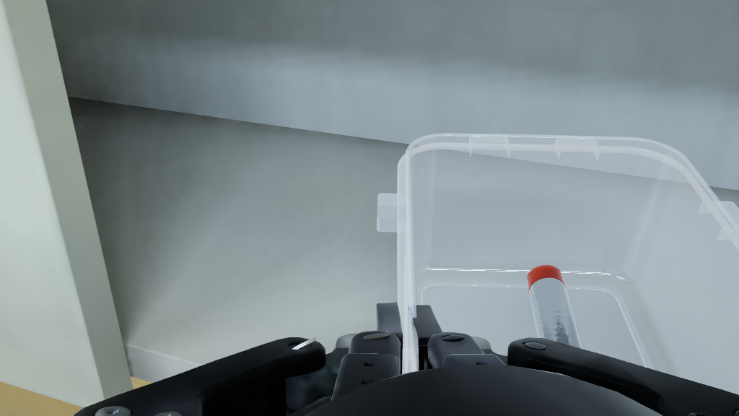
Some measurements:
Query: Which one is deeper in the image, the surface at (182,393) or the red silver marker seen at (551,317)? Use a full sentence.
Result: Comparing the red silver marker seen at (551,317) with the surface at (182,393), the object at greater depth is the red silver marker seen at (551,317).
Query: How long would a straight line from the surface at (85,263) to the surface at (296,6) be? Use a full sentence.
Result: distance from the surface at (85,263) to the surface at (296,6) is roughly 30.2 centimeters
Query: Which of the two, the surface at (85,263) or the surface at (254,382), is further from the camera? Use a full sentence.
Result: From the camera's viewpoint, the farther of the surface at (85,263) and the surface at (254,382) is the surface at (85,263).
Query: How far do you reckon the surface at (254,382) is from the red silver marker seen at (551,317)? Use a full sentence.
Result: The distance of the surface at (254,382) from the red silver marker seen at (551,317) is about 16.5 centimeters.
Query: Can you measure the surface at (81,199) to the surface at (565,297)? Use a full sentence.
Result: Taking depth into account, the surface at (81,199) and the surface at (565,297) are 21.3 centimeters apart.
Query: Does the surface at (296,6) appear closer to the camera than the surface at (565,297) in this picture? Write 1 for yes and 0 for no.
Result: 0
